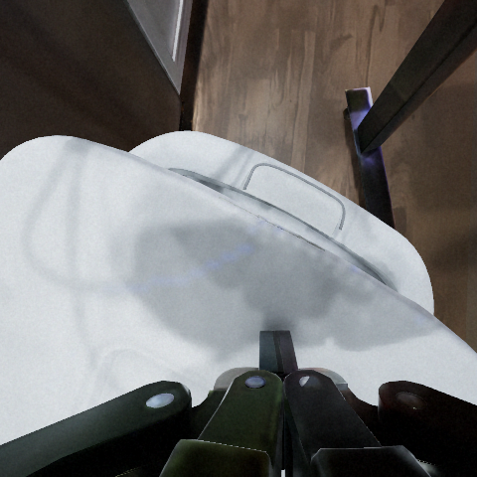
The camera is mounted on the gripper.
Before grasping, in my camera's picture, do I need to go up or down to point straight at the spot at pixel (18,396)?

down

I want to know the distance between the gripper fingertips and the spot at pixel (21,365). Answer in centimeters.

14.9 cm

In the gripper's frame of reference, is the spot at pixel (390,270) up or down from the jaws' axis, and how much (centimeters)?

up: 2.9 cm

How much further along its pointing direction must the tool tip go to reach the level of the spot at pixel (18,396) (centimeters)?

4.4 cm

Please say whether the spot at pixel (390,270) lies to the right of the robot's hand. Reply YES or NO.

YES

How far must the jaws travel forward to reach the level of the spot at pixel (390,270) (centimeters)?

8.2 cm

